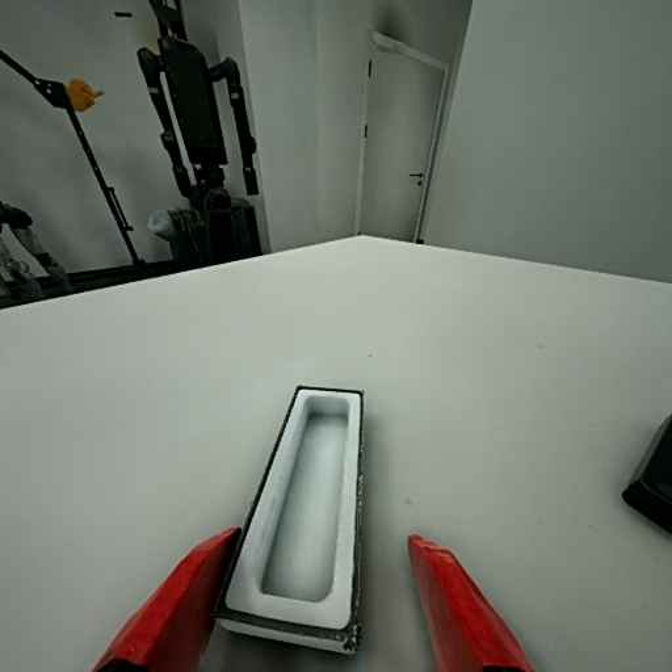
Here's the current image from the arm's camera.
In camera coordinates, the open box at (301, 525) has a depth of 11.1 centimeters.
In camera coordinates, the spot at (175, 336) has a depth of 25.8 centimeters.
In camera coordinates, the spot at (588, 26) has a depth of 58.4 centimeters.
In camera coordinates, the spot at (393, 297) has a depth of 35.0 centimeters.
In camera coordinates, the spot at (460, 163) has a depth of 90.0 centimeters.
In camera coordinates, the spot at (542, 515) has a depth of 11.9 centimeters.
